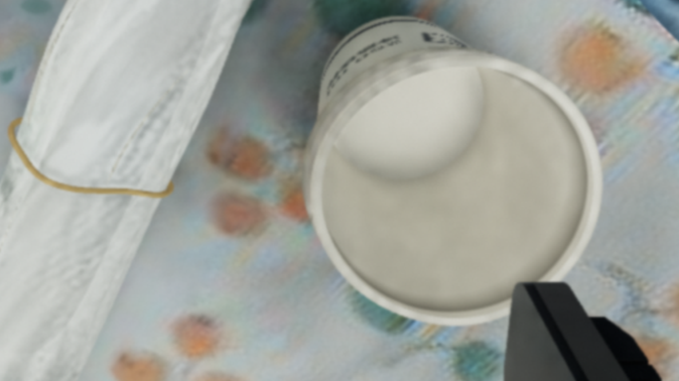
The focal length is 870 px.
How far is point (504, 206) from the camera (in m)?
0.265
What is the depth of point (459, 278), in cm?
25.1
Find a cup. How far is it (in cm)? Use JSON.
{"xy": [440, 199], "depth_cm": 28.9}
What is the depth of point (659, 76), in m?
0.301
